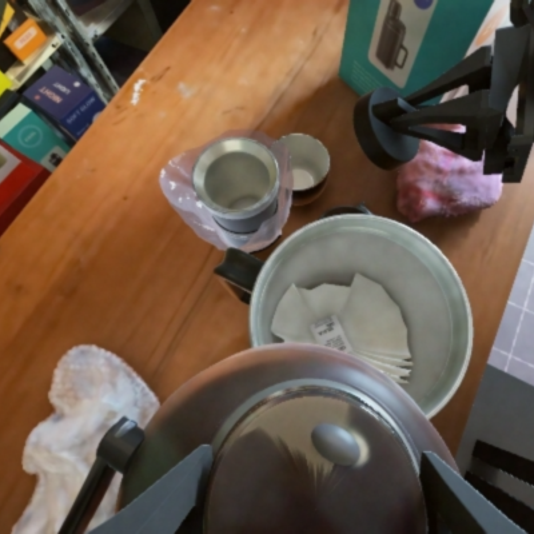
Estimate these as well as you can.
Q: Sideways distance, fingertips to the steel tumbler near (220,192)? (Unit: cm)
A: left 9.2 cm
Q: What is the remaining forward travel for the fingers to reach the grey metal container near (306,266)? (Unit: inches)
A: 7.9 in
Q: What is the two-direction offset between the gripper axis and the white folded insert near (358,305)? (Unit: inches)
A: right 1.7 in and down 2.0 in
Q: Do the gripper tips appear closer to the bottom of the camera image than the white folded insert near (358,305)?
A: yes
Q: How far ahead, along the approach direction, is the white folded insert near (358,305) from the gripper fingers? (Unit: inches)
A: 9.8 in
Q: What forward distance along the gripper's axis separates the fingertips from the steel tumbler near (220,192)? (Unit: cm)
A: 25.0 cm
